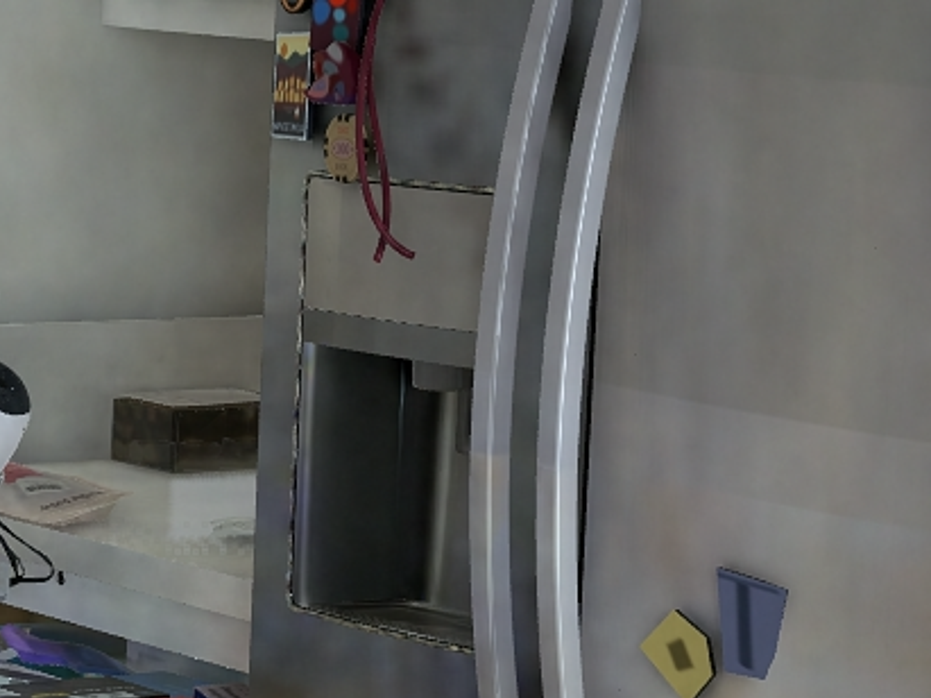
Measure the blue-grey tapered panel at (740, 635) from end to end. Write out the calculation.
Physical span ≈ 7.7 cm
Endpoints: (733, 672), (752, 577)
Span in pixels = √((752 − 733)² + (672 − 577)²) = 97 px
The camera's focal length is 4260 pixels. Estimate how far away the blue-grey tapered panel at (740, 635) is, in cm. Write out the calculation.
Depth = focal length × physical span ÷ span in pixels = 4260 × 7.7 ÷ 97 = 338.2 cm
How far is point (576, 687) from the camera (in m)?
3.385
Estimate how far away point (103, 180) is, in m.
4.698
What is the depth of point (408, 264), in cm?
356.7
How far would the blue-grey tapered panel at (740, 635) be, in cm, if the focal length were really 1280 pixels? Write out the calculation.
Depth = focal length × physical span ÷ span in pixels = 1280 × 7.7 ÷ 97 = 101.6 cm
